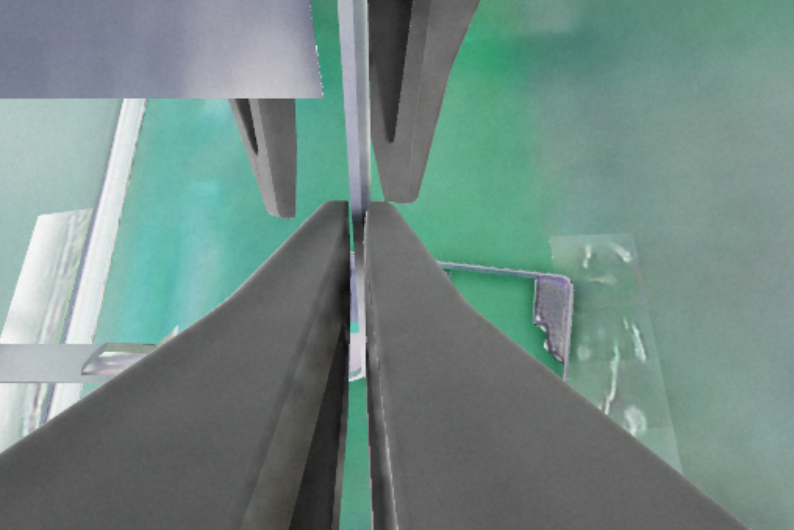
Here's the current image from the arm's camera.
Operator: Tell me how far the end effector's fingertips are from the metal rail located at (x=92, y=266). [inches]
Robot: 17.5 inches.
